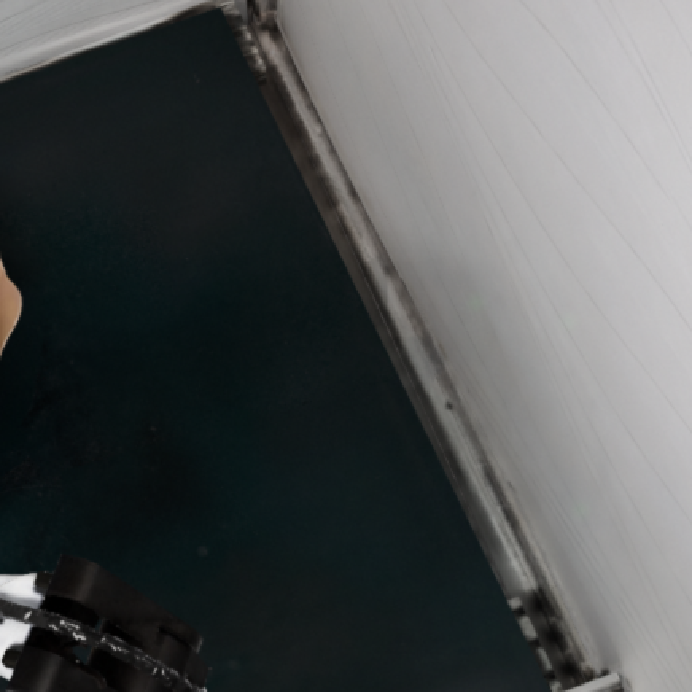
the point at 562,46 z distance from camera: 1.27 metres.
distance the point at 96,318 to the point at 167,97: 0.23 metres.
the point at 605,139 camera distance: 1.26 metres.
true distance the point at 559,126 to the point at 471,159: 0.22 metres.
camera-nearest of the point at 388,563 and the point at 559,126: The point at 559,126.
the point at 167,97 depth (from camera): 1.88 metres.
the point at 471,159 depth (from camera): 1.55 metres.
